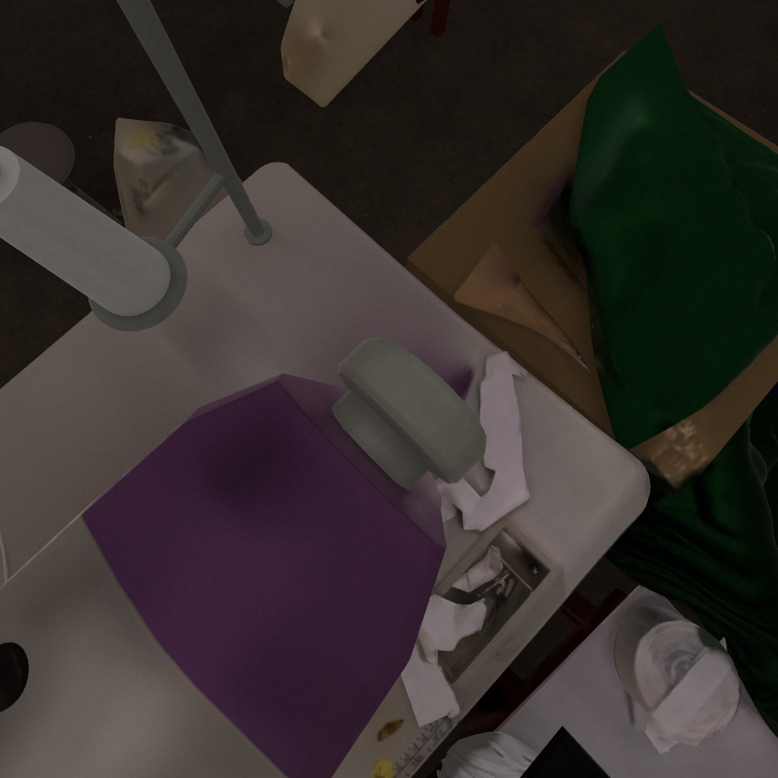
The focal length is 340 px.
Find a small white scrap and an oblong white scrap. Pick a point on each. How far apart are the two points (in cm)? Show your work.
Small white scrap: pixel (492, 562), depth ≈ 31.2 cm
Oblong white scrap: pixel (422, 687), depth ≈ 28.9 cm
Gap across the image ≈ 11.7 cm
Depth gap = 31.2 - 28.9 = 2.3 cm
Straight-line distance = sqrt(gap across the image^2 + depth gap^2) = sqrt(11.7^2 + 2.3^2) = 11.9 cm
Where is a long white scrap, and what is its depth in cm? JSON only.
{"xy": [495, 403], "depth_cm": 33.2}
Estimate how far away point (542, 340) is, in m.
0.420
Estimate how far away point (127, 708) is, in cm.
8.9
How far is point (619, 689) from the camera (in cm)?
50.9
